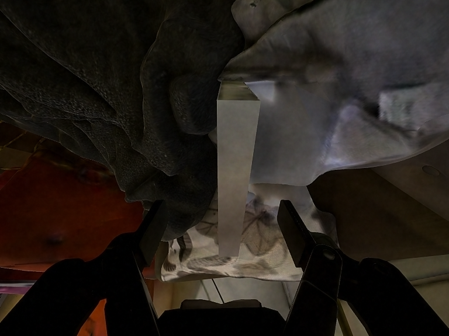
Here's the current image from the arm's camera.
<question>Give the distance from the end effector fingertips to the spot at pixel (172,201).</question>
<answer>approx. 150mm</answer>
<question>What planar nudge makes the fingers point straight at the spot at pixel (27,28)?</question>
<answer>left 193mm, up 134mm</answer>
<question>Do we move right or left to line up with the spot at pixel (389,46)?</question>
<answer>right</answer>
<question>What's the camera's distance to the spot at pixel (389,46)?</question>
<answer>approx. 99mm</answer>
